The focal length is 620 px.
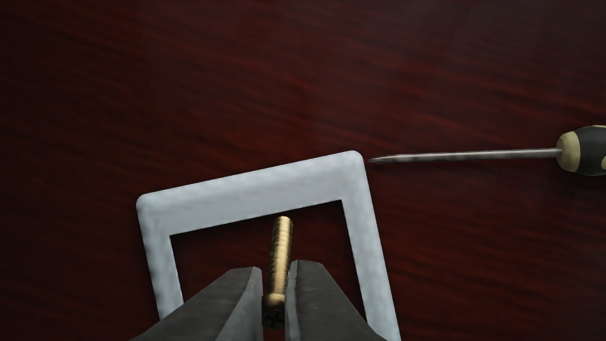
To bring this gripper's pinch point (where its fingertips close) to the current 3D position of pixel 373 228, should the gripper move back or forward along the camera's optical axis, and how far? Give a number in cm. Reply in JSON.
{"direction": "forward", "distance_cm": 13.4}

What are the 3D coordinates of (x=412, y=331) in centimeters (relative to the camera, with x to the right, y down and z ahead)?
(4.2, 6.1, 23.8)

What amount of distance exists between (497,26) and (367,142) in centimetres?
6.6

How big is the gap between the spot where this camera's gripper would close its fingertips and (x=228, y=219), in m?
0.133

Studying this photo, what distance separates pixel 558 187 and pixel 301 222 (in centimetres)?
9.9

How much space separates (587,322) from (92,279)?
19.0cm

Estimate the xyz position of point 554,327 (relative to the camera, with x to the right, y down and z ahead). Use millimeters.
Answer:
(96, 60, 238)

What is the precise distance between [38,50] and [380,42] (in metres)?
0.131

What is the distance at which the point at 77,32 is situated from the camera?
23.9 cm

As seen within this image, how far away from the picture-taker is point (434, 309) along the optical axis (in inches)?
9.37

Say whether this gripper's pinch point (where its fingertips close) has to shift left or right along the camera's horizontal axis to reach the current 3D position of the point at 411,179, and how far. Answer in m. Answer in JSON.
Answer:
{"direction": "right", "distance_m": 0.045}

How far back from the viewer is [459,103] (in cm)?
23.8

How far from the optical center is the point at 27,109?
23.9 cm

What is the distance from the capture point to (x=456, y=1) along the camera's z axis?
238 mm

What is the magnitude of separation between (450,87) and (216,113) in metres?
0.090

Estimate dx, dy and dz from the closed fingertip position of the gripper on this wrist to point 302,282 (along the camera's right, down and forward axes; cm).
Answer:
(0.4, -0.5, -1.6)

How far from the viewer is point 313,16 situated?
238mm

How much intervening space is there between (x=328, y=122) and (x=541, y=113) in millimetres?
81

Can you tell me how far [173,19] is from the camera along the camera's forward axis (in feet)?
0.782

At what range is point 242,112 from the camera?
238 millimetres

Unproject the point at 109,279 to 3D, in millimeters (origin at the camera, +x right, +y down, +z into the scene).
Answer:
(-74, 42, 239)

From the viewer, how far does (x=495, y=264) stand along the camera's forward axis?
0.780ft
